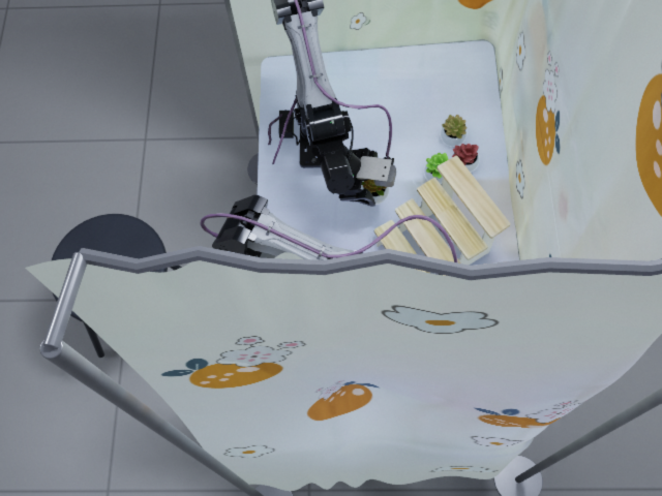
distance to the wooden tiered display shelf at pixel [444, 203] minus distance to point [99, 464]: -0.67 metres
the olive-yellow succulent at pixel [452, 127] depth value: 1.82 metres
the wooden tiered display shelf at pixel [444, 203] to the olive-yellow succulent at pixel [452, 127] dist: 0.24 metres
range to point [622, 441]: 2.31 metres
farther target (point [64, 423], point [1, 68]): Point [1, 68]
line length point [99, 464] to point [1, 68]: 1.55 metres
